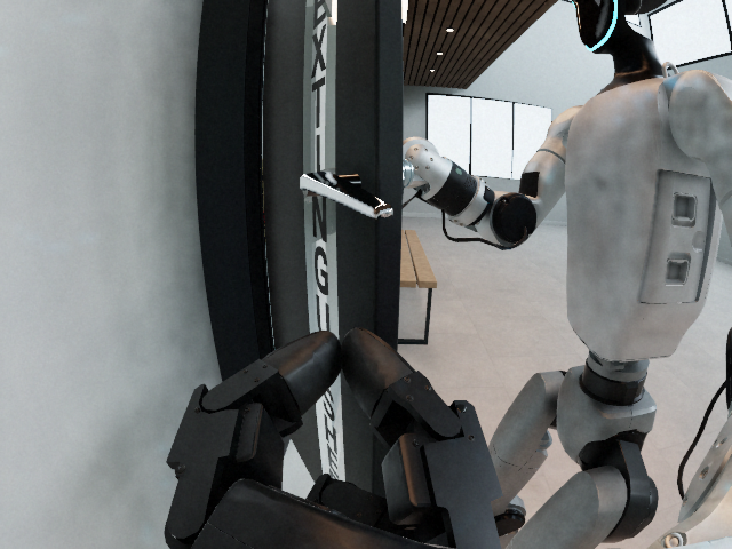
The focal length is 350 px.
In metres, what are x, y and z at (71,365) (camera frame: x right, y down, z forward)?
(-0.163, 0.050, 0.138)

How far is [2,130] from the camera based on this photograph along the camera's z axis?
83 millimetres

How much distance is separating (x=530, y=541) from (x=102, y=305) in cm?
48.8

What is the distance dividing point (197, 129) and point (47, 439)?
26.1cm

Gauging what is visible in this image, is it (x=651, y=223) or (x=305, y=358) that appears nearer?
(x=305, y=358)

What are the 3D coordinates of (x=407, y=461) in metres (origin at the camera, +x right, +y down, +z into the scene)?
(0.012, 0.052, 0.086)

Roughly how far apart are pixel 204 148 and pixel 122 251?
12.4 centimetres

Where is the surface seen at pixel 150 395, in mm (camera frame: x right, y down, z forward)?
(-160, 89, 212)

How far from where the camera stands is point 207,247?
0.959 ft

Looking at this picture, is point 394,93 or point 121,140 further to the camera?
point 121,140

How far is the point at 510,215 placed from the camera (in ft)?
1.276

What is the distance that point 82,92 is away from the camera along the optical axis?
129 millimetres

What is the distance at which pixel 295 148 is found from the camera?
211mm

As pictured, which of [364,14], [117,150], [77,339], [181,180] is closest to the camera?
[364,14]

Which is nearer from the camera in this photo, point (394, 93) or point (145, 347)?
point (394, 93)

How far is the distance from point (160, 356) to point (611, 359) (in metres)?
0.423

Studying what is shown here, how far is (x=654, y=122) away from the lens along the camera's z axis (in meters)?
0.195

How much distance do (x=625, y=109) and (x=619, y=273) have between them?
0.501ft

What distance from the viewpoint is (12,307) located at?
0.100 meters

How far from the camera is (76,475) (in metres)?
0.125

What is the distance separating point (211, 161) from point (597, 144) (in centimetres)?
36.0

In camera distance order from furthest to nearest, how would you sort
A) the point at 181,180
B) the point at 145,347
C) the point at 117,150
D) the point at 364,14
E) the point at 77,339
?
the point at 181,180, the point at 145,347, the point at 117,150, the point at 77,339, the point at 364,14

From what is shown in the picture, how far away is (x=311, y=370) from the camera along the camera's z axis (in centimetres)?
11.6
